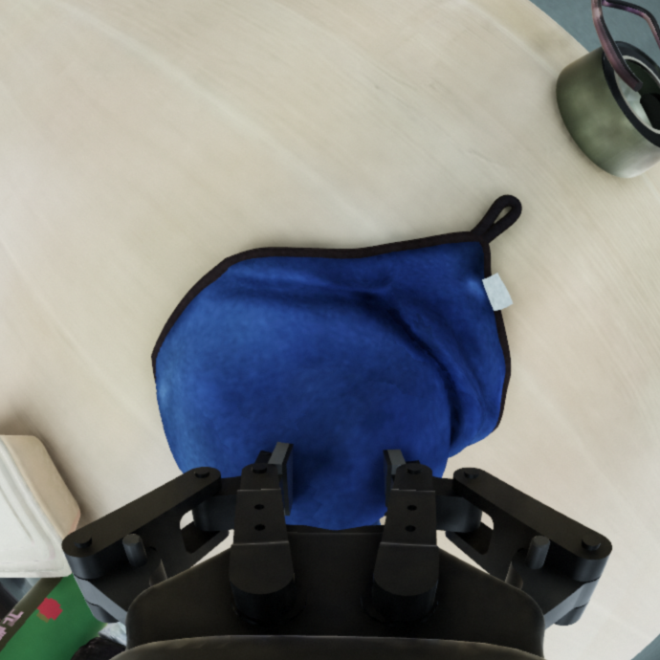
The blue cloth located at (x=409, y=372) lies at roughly 15.5 centimeters from the camera.
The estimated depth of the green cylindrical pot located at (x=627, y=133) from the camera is 14.3 centimeters.
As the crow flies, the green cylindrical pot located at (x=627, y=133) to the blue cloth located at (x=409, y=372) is 19.7 centimeters.
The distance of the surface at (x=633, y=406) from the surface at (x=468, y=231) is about 19.0 centimeters.
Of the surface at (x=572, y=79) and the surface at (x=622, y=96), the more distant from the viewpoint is the surface at (x=572, y=79).
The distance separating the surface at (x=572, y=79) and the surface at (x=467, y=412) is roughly 22.3 centimeters.
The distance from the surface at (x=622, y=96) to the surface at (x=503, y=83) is 8.1 centimeters.
